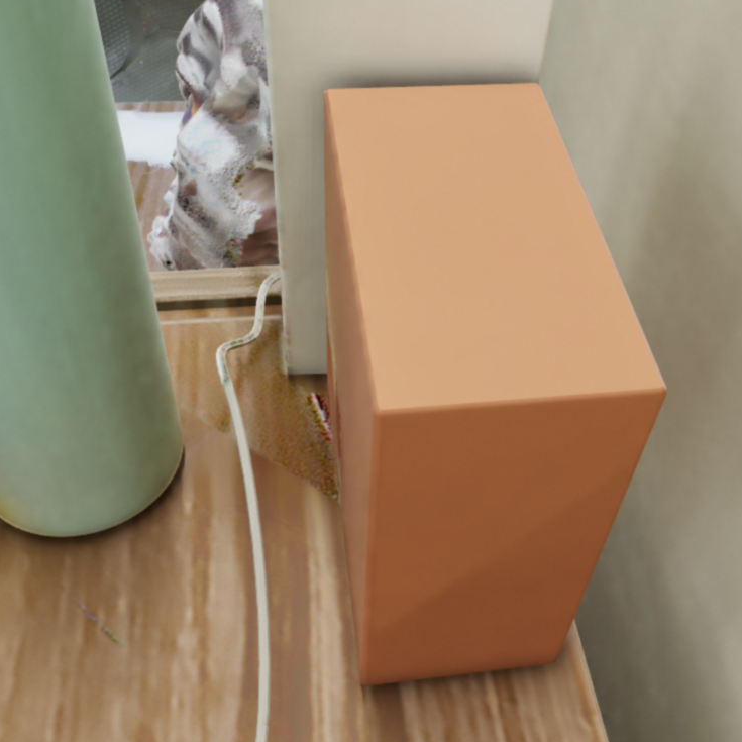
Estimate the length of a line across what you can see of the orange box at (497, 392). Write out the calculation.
True span ≈ 13.8 cm
Endpoints: (461, 84), (529, 666)
Span in the image = √((529 − 461)² + (666 − 84)²) = 586 px
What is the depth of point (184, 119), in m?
0.41
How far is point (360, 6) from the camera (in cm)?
20.7
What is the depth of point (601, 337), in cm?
16.6
